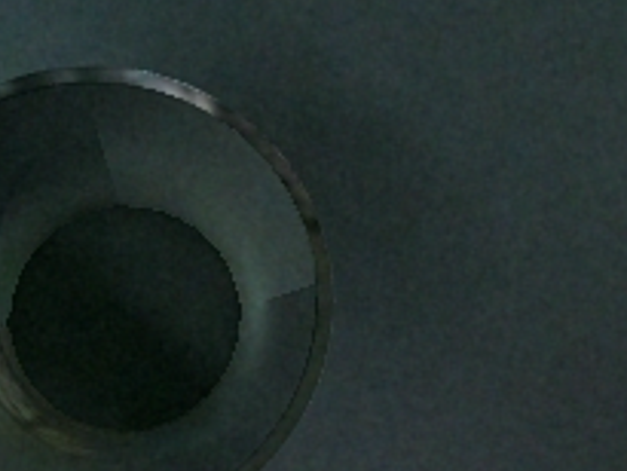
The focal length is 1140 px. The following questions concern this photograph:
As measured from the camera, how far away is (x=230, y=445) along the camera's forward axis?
18.90 inches

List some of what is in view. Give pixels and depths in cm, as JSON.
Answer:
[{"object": "dark grey bucket", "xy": [56, 218], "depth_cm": 63.3}]

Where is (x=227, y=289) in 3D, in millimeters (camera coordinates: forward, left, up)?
(654, 48, -31)

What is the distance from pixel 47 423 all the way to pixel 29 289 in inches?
3.26

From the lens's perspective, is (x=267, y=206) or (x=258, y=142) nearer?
(x=258, y=142)

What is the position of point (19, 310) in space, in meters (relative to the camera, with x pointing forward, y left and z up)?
(0.641, 0.160, -0.041)

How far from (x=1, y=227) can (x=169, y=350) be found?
124 mm

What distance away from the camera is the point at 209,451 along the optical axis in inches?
19.72

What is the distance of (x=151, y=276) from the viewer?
0.650m

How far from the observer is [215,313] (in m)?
0.652

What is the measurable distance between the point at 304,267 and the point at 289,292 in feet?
0.140

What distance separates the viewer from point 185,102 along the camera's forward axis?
1.457ft

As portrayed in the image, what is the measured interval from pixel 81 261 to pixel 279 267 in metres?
0.175

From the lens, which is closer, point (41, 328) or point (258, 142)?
point (258, 142)

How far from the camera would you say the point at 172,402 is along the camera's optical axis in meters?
0.644

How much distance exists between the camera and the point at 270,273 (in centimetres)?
54.1

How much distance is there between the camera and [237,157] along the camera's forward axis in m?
0.472

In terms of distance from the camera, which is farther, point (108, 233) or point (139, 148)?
point (108, 233)
